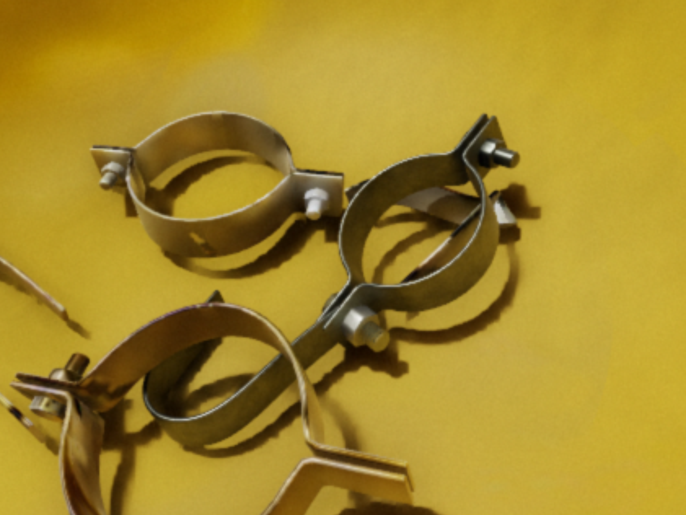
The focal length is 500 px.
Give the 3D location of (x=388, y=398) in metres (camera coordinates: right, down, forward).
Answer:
(0.013, 0.044, 0.168)

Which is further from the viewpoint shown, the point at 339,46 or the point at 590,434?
the point at 339,46

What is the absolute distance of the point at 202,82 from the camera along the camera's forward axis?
0.862ft

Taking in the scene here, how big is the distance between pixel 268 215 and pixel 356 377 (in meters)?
0.07

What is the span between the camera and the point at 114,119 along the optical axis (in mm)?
247

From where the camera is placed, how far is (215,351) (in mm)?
184

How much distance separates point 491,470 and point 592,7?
0.17 metres

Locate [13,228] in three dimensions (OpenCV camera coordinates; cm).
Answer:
(-14.8, -1.3, 20.6)

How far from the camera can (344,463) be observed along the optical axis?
0.12 meters

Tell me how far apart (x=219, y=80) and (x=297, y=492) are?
217mm

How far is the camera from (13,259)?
19.8 cm

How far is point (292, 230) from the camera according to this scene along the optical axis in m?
0.22

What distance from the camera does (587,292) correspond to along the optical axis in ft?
0.55

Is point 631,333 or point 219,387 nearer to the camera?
point 631,333

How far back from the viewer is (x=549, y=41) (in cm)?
21.1

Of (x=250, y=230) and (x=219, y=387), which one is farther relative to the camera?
(x=250, y=230)

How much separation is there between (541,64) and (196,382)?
7.34 inches
